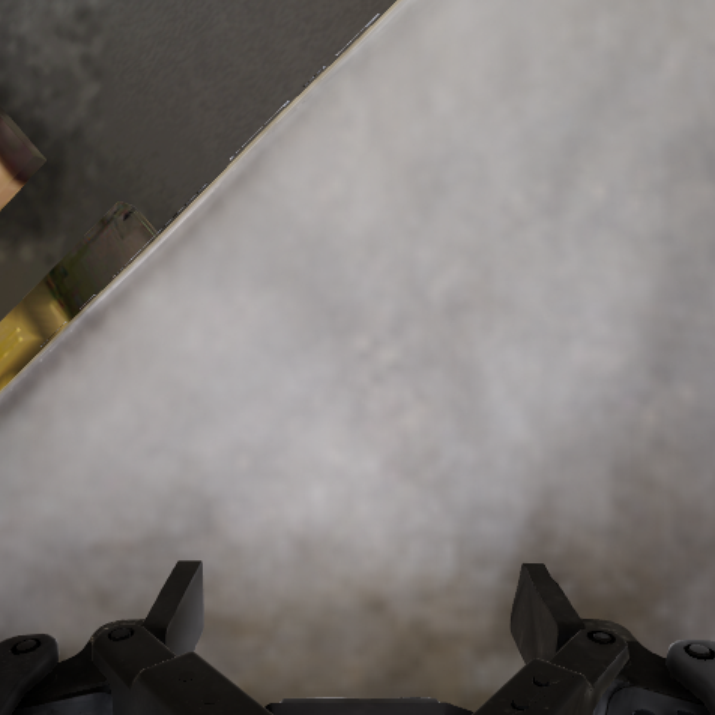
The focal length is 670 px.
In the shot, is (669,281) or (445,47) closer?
(669,281)

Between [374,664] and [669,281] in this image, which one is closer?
[669,281]

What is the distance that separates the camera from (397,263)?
0.234 metres

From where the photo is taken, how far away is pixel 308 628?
0.241m

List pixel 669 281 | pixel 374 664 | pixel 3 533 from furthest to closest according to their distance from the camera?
pixel 3 533, pixel 374 664, pixel 669 281

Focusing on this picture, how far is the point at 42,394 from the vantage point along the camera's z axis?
297 mm

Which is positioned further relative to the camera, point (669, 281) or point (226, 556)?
point (226, 556)

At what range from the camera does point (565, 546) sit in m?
0.226

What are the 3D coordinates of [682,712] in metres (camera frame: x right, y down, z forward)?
(0.063, 0.069, 0.130)

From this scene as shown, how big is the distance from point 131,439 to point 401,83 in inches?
6.89

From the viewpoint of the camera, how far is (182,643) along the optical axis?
0.162 m

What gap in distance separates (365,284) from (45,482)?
165mm

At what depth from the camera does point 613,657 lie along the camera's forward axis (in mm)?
133

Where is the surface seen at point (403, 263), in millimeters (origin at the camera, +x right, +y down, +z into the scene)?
(16, -33, 233)

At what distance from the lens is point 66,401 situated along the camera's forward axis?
0.290 meters

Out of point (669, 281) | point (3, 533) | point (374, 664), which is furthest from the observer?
point (3, 533)

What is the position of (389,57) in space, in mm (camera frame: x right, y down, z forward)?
(12, -114, 253)

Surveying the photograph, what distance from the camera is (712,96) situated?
215 millimetres

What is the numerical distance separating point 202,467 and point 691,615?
18.0 centimetres

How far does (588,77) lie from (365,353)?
4.72 inches

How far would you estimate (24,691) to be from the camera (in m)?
0.124

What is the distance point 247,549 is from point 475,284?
12.6 cm

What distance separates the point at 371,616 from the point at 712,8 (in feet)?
0.772
